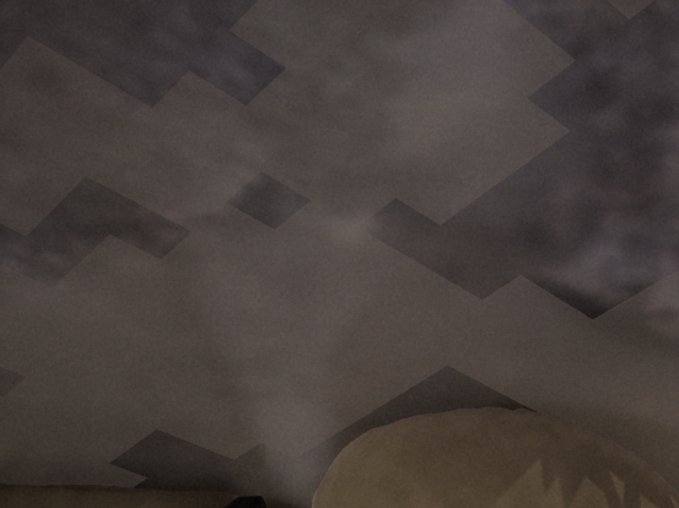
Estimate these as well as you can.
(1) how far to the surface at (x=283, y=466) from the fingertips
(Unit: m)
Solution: 0.027
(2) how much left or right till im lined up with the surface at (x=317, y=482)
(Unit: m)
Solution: 0.022 to the left
